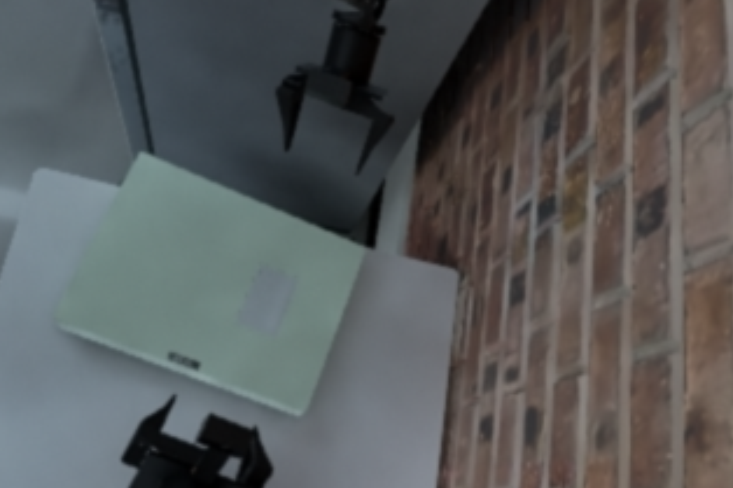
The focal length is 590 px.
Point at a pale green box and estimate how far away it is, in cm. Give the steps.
Pixel: (255, 293)
Edge pixels: (93, 237), (338, 328)
Span in pixels = sqrt((338 - 93)^2 + (328 - 237)^2) = 261 px
Physical span: about 31.7 cm
Distance = focal length * physical span / span in pixels = 590 * 31.7 / 261 = 71.7 cm
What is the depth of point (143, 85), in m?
1.087
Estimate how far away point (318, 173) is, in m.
1.351
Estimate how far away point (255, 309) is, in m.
0.743
